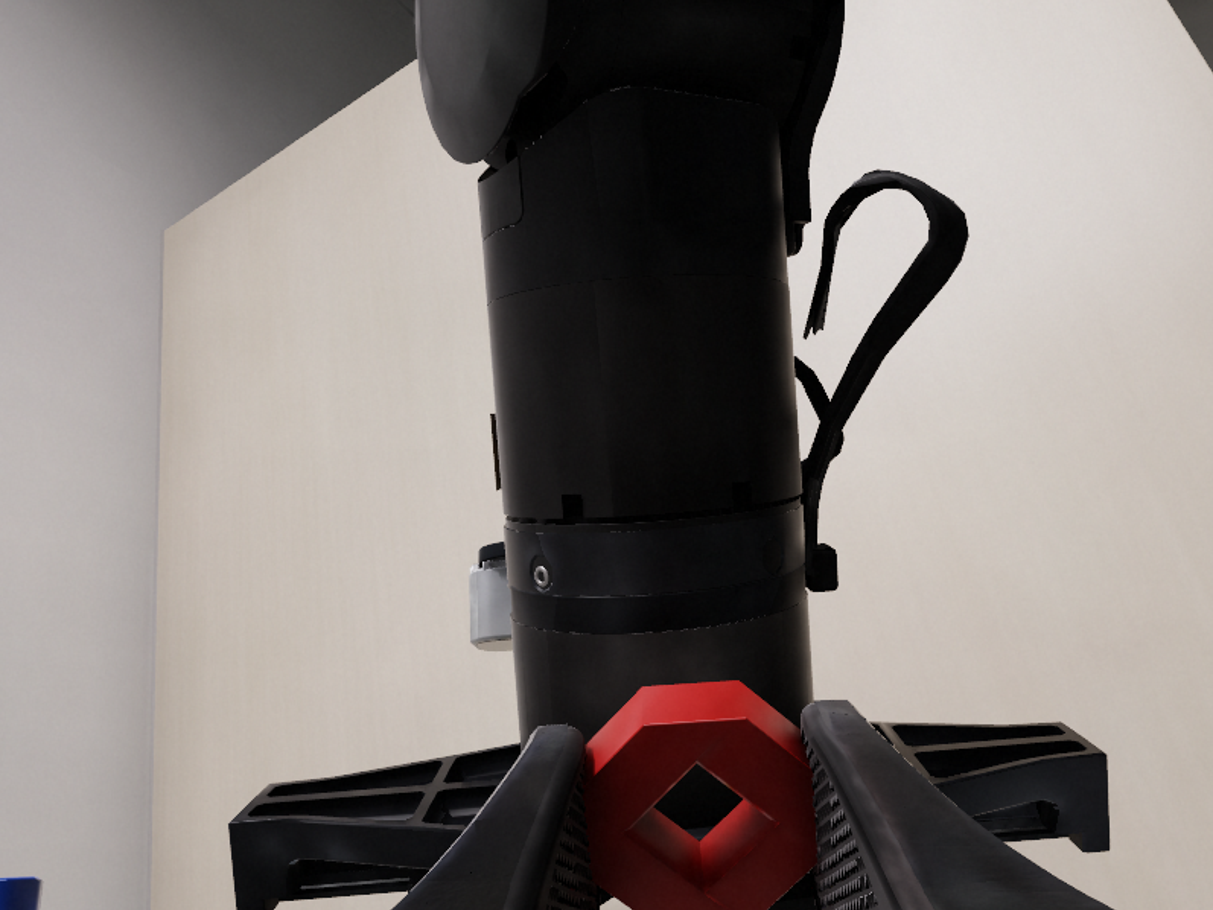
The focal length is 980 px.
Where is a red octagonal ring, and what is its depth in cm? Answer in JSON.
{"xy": [706, 898], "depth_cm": 11.7}
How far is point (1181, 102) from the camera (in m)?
0.447
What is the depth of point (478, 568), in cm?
26.2
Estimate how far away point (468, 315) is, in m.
0.630
